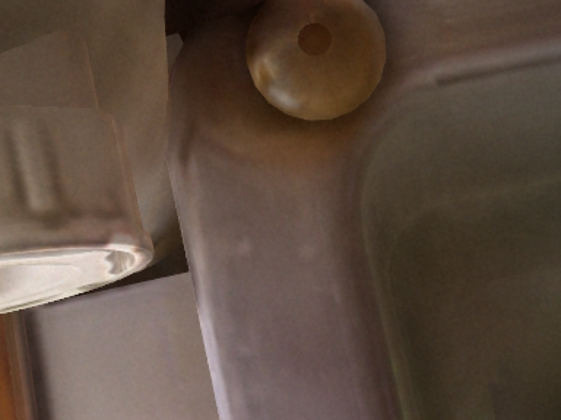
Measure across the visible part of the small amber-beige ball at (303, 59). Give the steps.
Real size ≈ 3.3 cm
Edges: (247, 59), (385, 59)
Size in the image = 385 − 247 = 138 px
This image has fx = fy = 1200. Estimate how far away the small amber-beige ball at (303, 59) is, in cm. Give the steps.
Distance from the camera = focal length × real size / size in the image = 1200 × 3.3 / 138 = 28.7 cm
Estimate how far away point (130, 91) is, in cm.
22.8
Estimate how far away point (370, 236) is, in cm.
32.5
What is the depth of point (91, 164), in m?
0.171
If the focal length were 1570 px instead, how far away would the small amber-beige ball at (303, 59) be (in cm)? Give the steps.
Distance from the camera = focal length × real size / size in the image = 1570 × 3.3 / 138 = 37.5 cm
